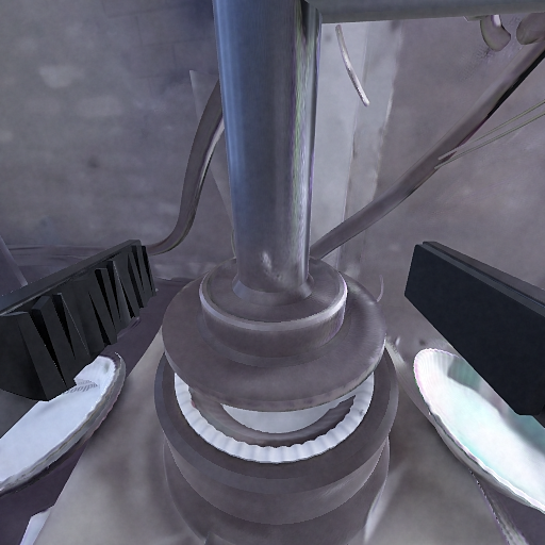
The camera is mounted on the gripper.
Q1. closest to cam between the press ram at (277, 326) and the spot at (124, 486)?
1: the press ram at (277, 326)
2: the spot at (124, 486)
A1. 1

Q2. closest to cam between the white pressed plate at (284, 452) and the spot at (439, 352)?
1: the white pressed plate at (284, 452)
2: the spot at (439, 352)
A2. 1

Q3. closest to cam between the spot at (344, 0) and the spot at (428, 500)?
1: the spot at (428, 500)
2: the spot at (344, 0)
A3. 2

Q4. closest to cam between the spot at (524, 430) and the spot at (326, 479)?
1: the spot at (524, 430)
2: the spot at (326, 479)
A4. 2

